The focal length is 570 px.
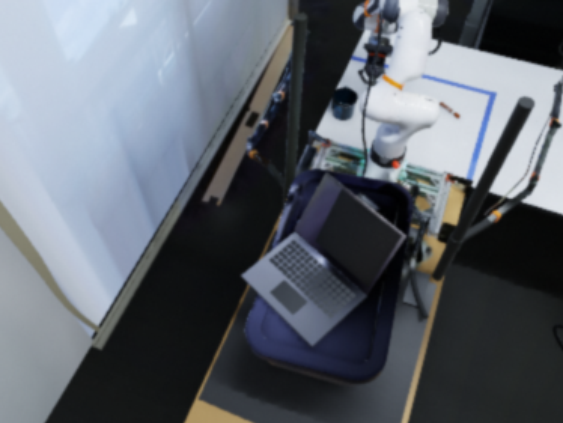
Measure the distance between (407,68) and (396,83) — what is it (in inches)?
2.15

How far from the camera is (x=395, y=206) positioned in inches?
72.94

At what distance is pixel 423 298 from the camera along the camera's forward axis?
6.214 ft

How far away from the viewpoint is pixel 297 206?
1.852m

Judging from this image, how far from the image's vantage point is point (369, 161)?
80.15 inches

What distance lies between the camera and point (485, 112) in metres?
2.364

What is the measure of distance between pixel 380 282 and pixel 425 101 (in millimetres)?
586

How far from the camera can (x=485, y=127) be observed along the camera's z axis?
7.611 feet

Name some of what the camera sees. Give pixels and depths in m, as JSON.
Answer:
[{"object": "dark blue mug", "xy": [342, 110], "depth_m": 2.286}, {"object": "laptop", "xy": [316, 286], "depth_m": 1.689}]

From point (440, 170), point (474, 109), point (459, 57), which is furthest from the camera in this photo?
point (459, 57)

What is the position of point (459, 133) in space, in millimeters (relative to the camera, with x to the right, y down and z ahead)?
(718, -315, 2303)

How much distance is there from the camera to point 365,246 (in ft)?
5.411

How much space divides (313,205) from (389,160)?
40.2 centimetres

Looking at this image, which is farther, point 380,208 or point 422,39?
point 380,208

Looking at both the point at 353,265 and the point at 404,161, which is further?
the point at 404,161

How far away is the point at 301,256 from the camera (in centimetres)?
174.8

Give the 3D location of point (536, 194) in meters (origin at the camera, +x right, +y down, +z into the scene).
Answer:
(0.944, -0.062, 2.142)

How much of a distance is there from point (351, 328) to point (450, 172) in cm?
87.0
